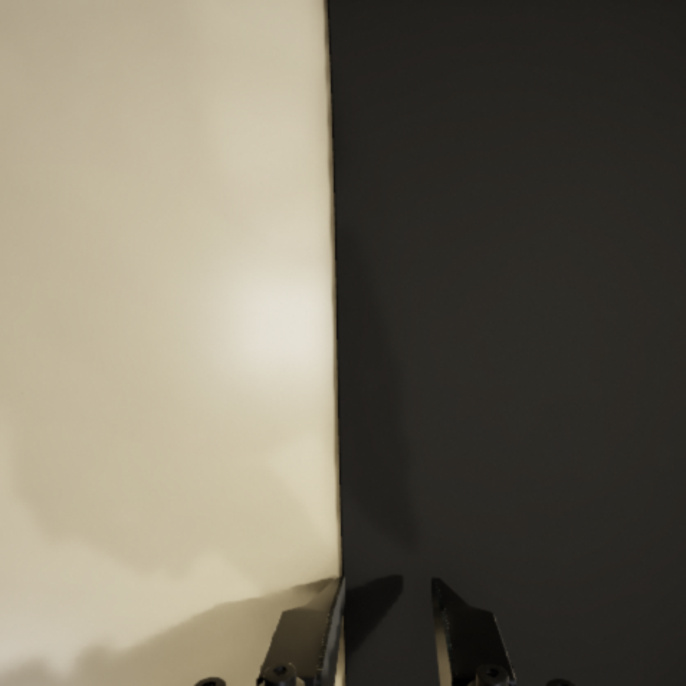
**Question:** How far apart are the fingertips and point (492,193)?
**Answer:** The fingertips are 13.6 centimeters from point (492,193).

**Question:** fingertips to point (593,403), full move in tool frame pls
**Answer:** 8.4 centimeters to the right, 4.8 centimeters up and 6.0 centimeters forward to get there.

